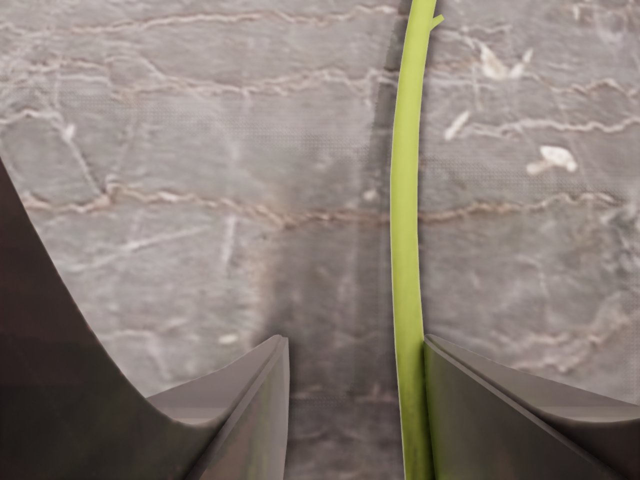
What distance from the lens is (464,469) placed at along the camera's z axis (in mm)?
95

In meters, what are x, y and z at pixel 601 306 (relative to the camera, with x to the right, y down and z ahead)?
(0.059, 0.014, 0.153)

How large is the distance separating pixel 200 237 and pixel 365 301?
36mm

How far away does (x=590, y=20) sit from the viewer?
0.559ft

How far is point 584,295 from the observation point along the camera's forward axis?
0.153 meters

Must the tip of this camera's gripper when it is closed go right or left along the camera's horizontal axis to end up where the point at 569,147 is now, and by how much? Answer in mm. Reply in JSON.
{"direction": "right", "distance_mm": 50}

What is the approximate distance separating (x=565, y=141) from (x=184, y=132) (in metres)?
0.084

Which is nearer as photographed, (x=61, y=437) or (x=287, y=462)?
(x=61, y=437)

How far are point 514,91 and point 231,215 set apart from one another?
70mm

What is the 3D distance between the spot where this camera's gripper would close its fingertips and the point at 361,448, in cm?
2.0

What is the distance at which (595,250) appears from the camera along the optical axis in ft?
0.512

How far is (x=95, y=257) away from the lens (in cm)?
14.2

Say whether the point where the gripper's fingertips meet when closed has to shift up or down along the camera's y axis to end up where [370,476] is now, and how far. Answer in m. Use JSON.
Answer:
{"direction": "down", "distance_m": 0.024}

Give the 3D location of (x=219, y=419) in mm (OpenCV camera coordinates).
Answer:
(-9, 16, 65)

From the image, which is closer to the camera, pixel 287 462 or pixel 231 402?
pixel 231 402

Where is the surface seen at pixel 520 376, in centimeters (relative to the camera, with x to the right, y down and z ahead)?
(2.4, 1.6, 8.7)

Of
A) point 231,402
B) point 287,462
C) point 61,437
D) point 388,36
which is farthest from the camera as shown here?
point 388,36

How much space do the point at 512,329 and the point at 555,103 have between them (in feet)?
0.174

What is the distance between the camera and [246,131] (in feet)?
0.500

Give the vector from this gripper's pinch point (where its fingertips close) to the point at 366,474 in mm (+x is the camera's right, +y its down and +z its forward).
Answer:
(3, 24, 4)

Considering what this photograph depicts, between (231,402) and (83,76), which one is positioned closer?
(231,402)

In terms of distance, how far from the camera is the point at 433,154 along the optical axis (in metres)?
0.157

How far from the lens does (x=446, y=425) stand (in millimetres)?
105

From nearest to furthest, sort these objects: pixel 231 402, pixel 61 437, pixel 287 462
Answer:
pixel 61 437, pixel 231 402, pixel 287 462

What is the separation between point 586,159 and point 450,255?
3.9 centimetres

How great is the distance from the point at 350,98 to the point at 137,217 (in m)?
0.052

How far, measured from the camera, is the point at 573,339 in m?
0.150
